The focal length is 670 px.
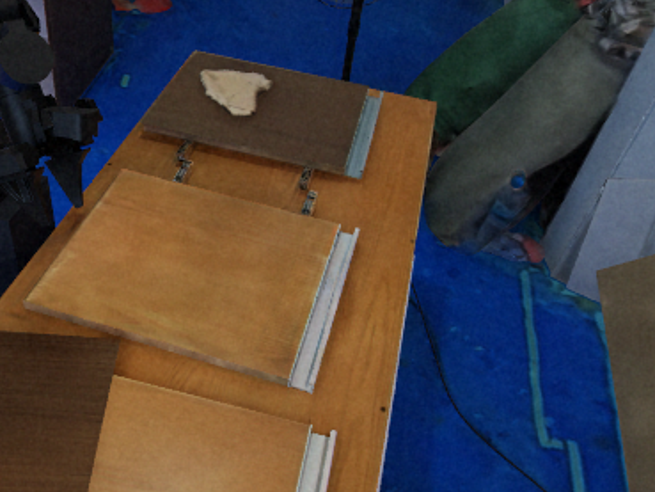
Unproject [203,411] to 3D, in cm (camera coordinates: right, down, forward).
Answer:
(-16.4, 21.8, 86.7)

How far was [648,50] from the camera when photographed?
1.860 metres

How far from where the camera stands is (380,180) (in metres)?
1.361

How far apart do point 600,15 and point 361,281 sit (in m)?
1.292

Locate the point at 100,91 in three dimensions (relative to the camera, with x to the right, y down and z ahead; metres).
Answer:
(-0.898, -0.610, 2.601)

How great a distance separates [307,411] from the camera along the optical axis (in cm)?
92.0

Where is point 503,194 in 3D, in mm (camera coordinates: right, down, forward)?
(537, -157, 2169)

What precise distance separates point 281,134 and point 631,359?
898 mm

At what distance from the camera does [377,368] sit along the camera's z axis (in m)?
0.998

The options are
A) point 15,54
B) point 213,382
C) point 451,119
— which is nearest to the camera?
point 15,54

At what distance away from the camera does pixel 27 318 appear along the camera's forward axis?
954 mm

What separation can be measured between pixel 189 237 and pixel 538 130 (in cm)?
133.2

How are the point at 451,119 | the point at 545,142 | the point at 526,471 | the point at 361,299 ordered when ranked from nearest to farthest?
1. the point at 361,299
2. the point at 526,471
3. the point at 545,142
4. the point at 451,119

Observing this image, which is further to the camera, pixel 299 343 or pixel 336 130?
pixel 336 130

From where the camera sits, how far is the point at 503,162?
2.165 m

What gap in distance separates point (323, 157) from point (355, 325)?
0.414 m

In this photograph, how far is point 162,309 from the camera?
985 millimetres

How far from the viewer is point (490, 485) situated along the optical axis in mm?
1612

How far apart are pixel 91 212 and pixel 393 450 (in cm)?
94.4

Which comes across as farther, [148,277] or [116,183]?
[116,183]

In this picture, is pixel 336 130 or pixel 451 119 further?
pixel 451 119

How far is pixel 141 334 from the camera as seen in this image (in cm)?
94.6

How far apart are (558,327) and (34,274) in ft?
5.073
